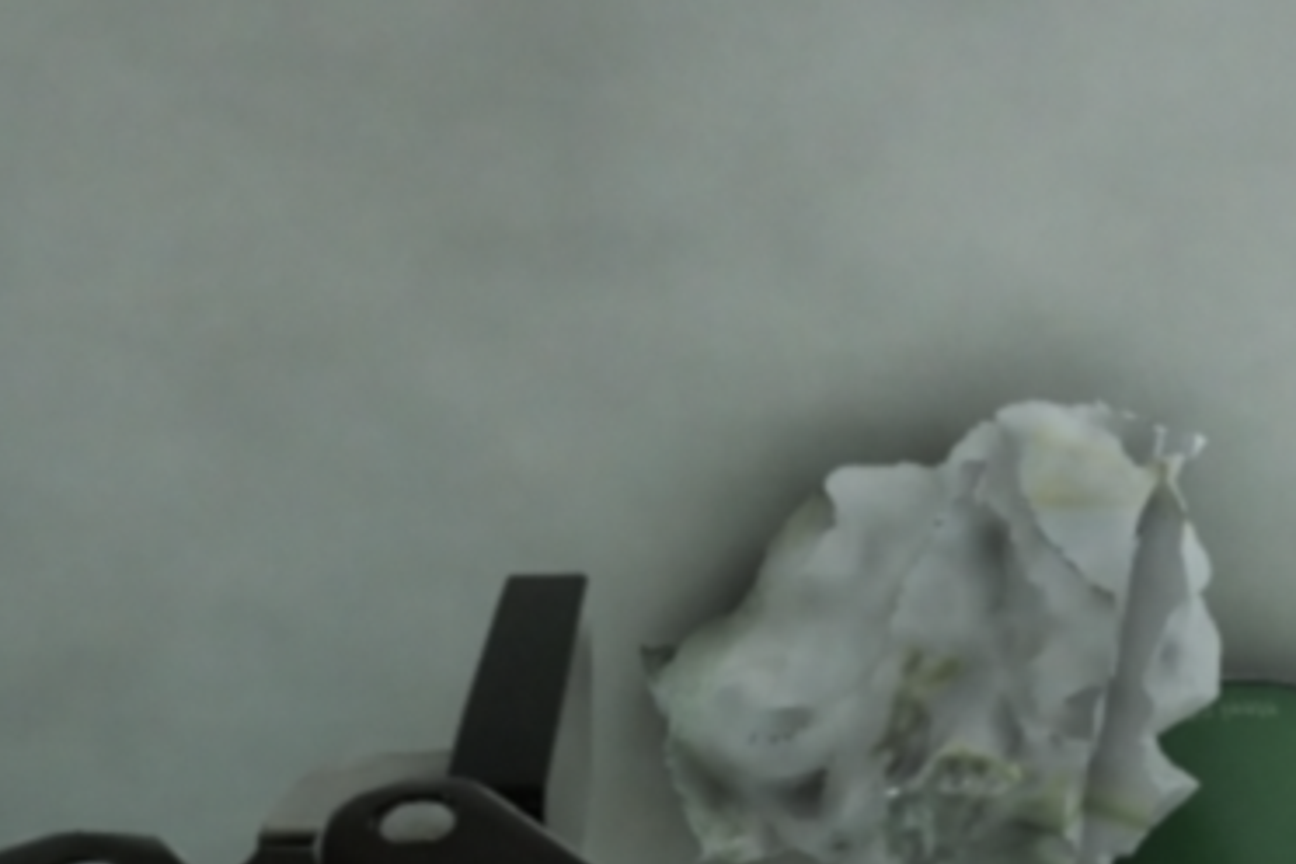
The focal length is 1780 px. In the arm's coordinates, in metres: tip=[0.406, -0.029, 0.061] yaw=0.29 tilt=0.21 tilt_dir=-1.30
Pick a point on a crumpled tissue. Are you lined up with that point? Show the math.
Crumpled tissue: pixel (1008, 712)
Spot straight below the gripper: (1034, 508)
Error right in the image ≈ -0.001 m
Error up in the image ≈ -0.025 m
Image right, in the arm's axes = (cos(yaw), sin(yaw)) = (cos(0.29), sin(0.29)) = (0.958, 0.286)
Image up, in the arm's axes = (-sin(yaw), cos(yaw)) = (-0.286, 0.958)
Move = error right · image right + error up · image up = -0.001 · (0.958, 0.286) + (-0.025) · (-0.286, 0.958) = (0.006, -0.024) m
New position = tip + move = (0.406, -0.029) + (0.006, -0.024) = (0.412, -0.053) m
Distance to move = √(0.006² + (-0.024)²) = 0.025 m
Lined up (within 0.02 m)? 0.025 ≥ 0.02, so no
